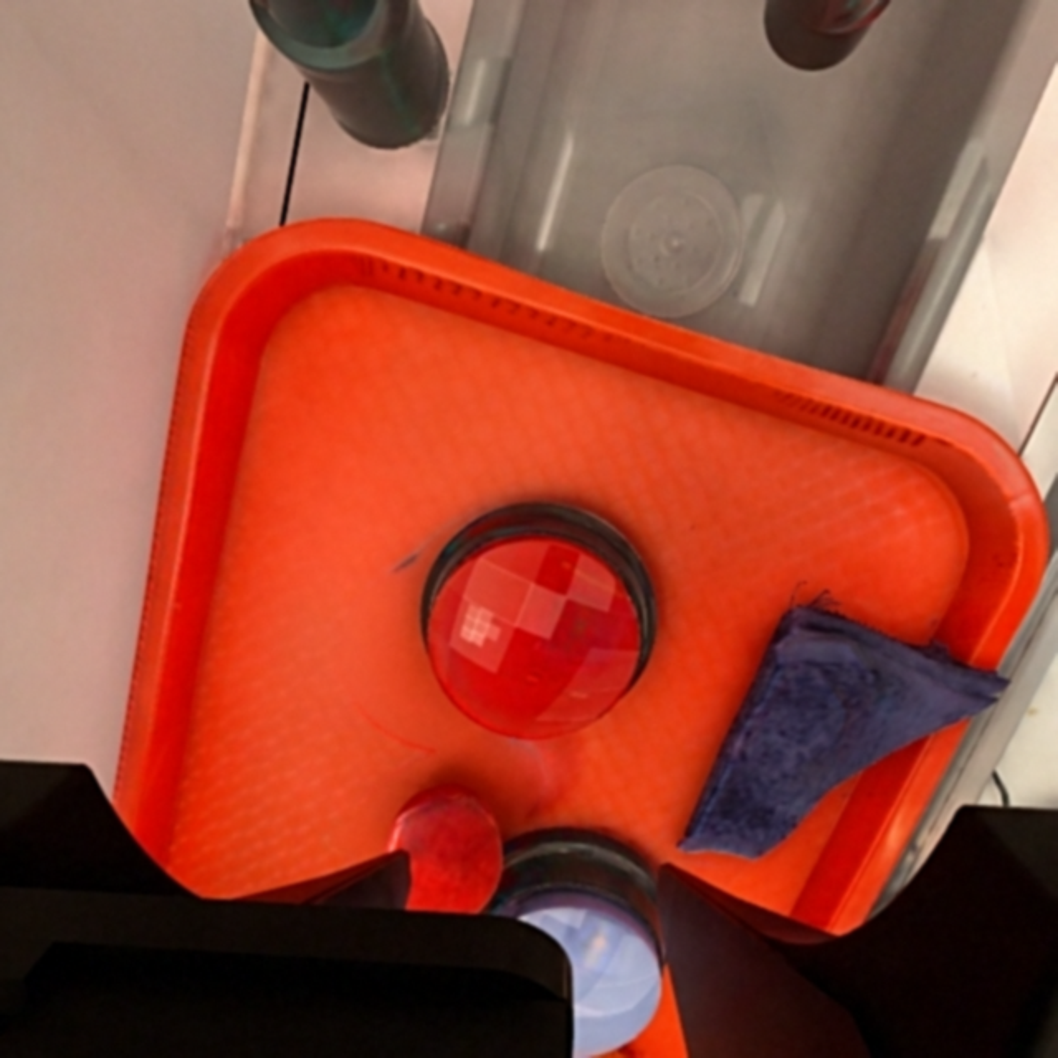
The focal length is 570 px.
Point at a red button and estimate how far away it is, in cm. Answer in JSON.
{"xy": [521, 587], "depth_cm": 18.0}
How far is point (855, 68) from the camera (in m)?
0.23
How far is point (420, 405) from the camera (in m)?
0.20
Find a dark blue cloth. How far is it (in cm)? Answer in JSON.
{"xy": [832, 686], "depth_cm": 19.9}
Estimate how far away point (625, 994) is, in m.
0.21
